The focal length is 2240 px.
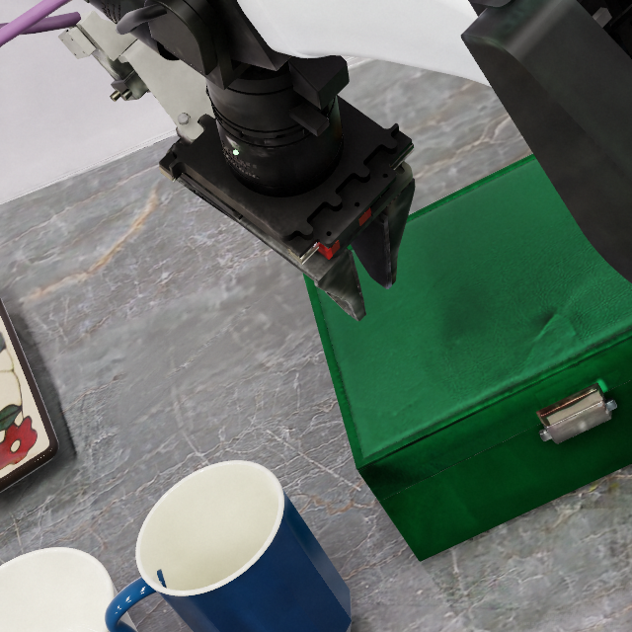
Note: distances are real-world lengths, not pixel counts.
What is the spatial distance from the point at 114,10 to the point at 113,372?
484mm

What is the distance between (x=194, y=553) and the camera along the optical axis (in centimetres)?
119.1

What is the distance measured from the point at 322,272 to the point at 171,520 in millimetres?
192

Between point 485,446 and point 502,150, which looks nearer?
point 485,446

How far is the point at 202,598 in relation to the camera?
1.118 m

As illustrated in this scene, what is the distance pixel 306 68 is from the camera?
951mm

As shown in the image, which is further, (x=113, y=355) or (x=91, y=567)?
(x=113, y=355)

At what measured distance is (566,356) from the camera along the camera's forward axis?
1.149 m

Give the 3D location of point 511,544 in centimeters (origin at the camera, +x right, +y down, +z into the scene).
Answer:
(10.4, 12.2, 119.9)

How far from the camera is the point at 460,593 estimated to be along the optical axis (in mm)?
1191

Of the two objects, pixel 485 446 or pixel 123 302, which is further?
pixel 123 302

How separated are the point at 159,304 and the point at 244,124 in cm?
49.5

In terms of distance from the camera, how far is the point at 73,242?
5.149 feet

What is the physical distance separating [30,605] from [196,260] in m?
0.305

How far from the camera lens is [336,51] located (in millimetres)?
867

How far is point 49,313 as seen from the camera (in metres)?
1.525

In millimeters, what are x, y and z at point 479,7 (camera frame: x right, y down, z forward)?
(53, -100, 729)
